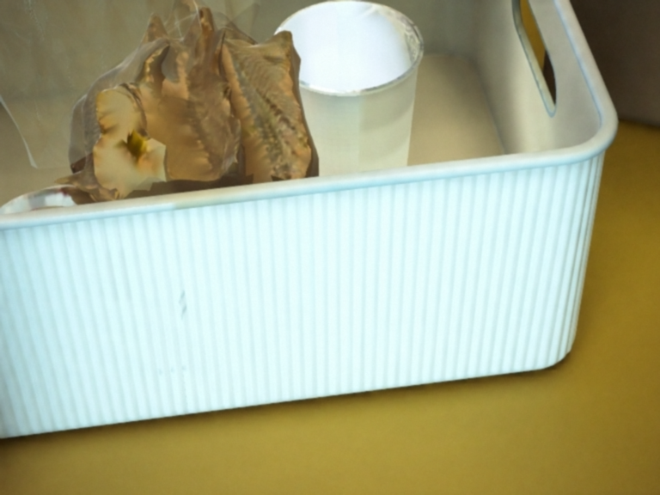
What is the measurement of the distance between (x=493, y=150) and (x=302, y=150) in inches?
9.55

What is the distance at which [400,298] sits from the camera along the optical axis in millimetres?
880

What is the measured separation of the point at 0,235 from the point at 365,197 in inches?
6.63

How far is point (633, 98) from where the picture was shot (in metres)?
1.07

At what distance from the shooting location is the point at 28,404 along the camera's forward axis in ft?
2.93

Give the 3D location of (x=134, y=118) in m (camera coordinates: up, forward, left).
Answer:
(0.060, 0.820, 0.090)

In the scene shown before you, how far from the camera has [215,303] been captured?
86.3 centimetres

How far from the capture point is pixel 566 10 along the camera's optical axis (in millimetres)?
902

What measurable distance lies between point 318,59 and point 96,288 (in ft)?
0.75

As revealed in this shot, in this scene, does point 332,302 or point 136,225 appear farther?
point 332,302

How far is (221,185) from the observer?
831mm

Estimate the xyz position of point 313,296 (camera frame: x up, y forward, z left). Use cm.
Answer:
(-2.4, 86.9, 0.8)

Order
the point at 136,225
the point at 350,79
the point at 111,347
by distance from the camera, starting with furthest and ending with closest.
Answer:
the point at 350,79 > the point at 111,347 > the point at 136,225

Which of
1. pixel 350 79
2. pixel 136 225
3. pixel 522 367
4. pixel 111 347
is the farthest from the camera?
pixel 350 79

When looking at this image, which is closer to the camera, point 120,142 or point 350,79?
point 120,142

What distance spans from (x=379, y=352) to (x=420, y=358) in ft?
0.08

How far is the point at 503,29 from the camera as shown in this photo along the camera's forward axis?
103.4cm

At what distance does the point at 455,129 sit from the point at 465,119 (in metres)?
0.01

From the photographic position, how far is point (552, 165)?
0.82 metres

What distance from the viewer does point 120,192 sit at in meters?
0.83

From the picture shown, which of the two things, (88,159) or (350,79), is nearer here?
(88,159)

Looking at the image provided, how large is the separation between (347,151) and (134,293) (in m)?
0.17

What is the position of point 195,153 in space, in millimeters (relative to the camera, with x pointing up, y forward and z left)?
(44, 835, 63)
